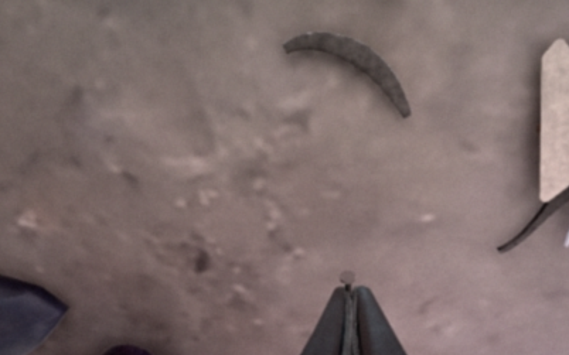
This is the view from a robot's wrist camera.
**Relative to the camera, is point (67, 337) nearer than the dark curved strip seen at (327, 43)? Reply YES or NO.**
NO.

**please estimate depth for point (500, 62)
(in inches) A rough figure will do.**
4 in.

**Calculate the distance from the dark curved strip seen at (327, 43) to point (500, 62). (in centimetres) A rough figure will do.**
6 cm.

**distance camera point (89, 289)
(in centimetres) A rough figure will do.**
19 cm.

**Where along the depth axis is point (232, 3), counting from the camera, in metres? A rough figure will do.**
0.12 m.

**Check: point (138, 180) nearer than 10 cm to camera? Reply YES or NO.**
NO.

